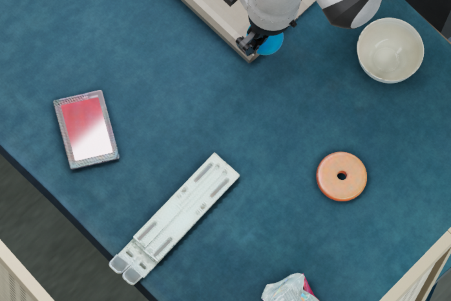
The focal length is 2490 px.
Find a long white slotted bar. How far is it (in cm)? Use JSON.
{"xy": [162, 242], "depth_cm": 428.4}
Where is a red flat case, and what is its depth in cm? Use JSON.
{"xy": [89, 125], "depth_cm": 435.4}
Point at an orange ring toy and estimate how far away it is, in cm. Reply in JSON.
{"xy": [358, 169], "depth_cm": 433.9}
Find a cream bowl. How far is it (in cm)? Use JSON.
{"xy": [384, 55], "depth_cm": 441.8}
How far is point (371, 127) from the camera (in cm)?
438.0
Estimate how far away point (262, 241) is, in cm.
430.8
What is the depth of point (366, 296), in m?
4.28
